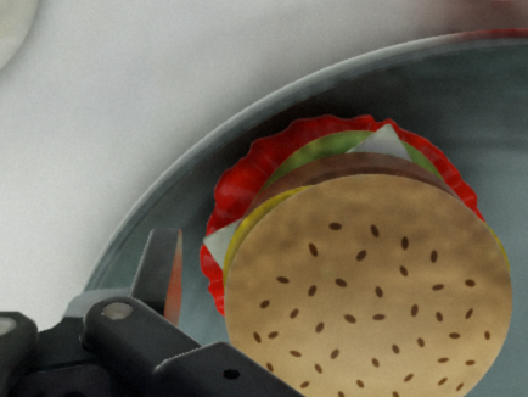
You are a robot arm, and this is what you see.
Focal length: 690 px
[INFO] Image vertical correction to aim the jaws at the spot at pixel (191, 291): Down
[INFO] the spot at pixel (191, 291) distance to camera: 0.220 m
